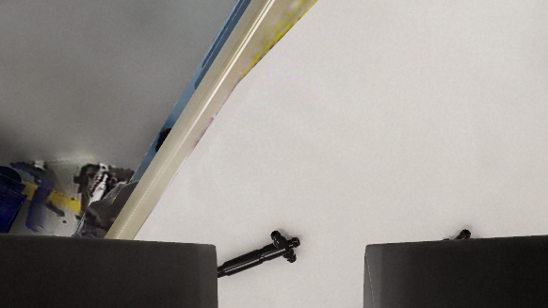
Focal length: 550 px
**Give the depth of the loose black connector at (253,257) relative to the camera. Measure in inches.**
11.7 in

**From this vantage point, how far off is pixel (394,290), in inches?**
2.5 in

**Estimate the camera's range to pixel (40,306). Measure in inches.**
1.2 in

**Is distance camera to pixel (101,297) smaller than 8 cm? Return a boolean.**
True

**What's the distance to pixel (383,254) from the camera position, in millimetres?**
69 mm

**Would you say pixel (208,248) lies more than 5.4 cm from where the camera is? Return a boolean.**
True

